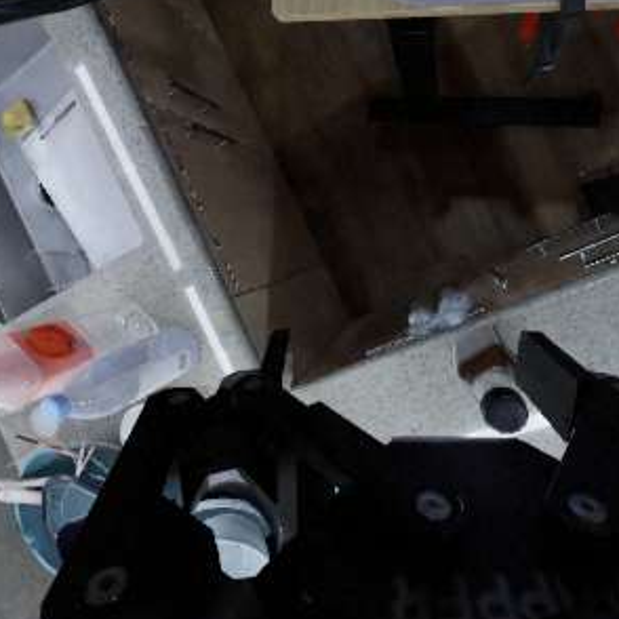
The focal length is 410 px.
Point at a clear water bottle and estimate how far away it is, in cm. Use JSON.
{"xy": [137, 369], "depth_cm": 56.7}
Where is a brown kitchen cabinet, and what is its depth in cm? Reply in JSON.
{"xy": [544, 253], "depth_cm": 99.6}
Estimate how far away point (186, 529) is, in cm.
6.7
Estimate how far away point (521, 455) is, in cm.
8.9
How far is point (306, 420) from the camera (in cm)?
8.9
